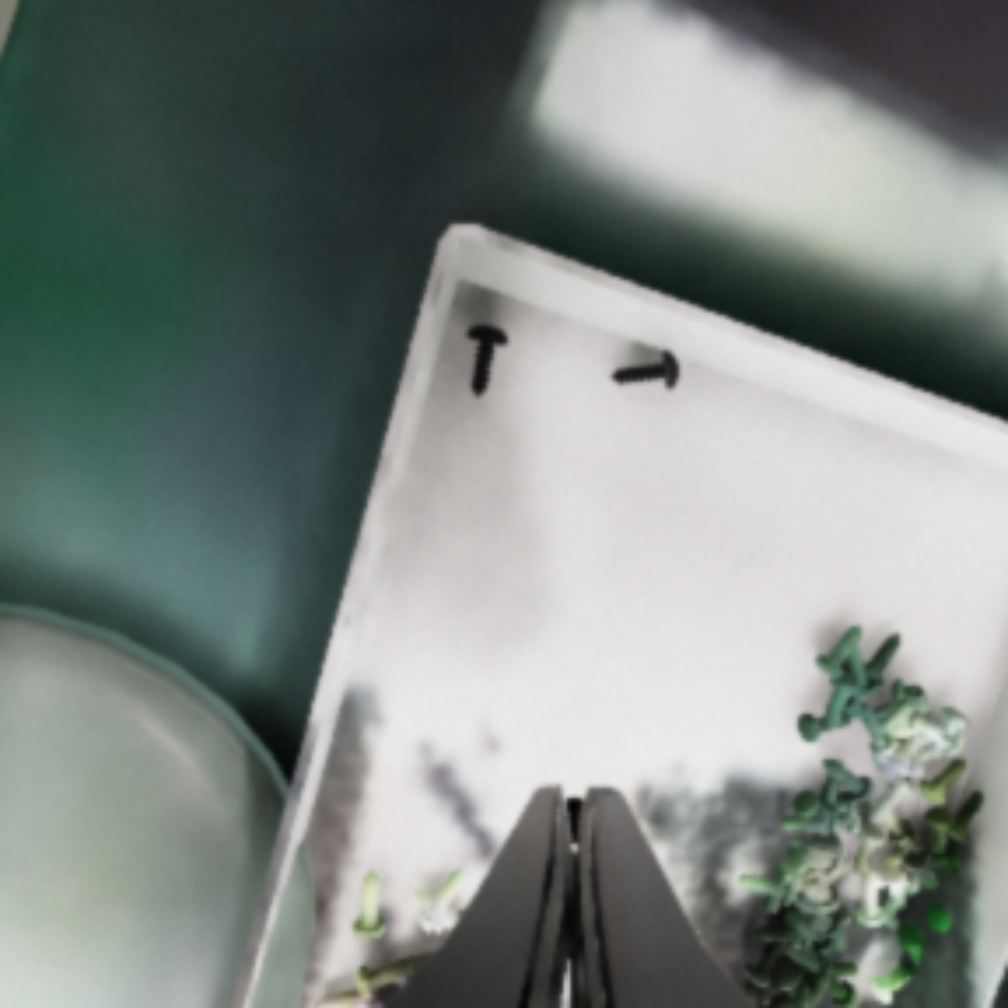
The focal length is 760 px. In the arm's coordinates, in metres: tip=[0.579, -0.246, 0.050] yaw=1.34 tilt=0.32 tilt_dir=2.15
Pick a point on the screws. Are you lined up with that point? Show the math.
Screws: at (799, 939)
Spot straight below the gripper: (538, 747)
Error right in the image: about 0.043 m
Error up in the image: about -0.037 m
Image right, in the arm's axes = (cos(yaw), sin(yaw)) = (cos(1.34), sin(1.34)) = (0.229, 0.973)
Image up, in the arm's axes = (-sin(yaw), cos(yaw)) = (-0.973, 0.229)
Move = error right * image right + error up * image up = 0.043 * (0.229, 0.973) + (-0.037) * (-0.973, 0.229) = (0.046, 0.033) m
New position = tip + move = (0.579, -0.246) + (0.046, 0.033) = (0.625, -0.213) m
Distance to move = sqrt(0.046^2 + 0.033^2) = 0.057 m
Lined up (within 0.02 m)? 0.057 >= 0.02, so no
